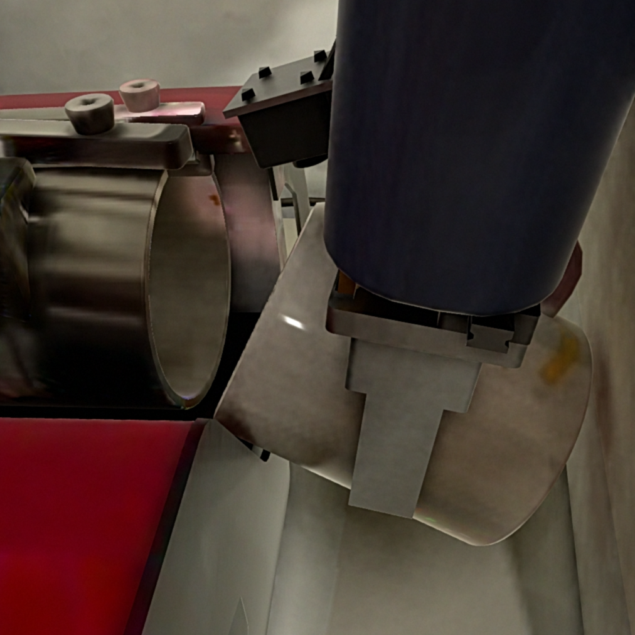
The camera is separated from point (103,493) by 0.138 m.
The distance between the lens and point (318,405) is 0.197 m.
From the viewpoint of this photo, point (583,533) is 0.248 m away.
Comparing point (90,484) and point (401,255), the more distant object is point (90,484).
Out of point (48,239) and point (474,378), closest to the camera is point (474,378).
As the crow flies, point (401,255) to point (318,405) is 0.092 m.
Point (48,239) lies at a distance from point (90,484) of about 0.100 m.
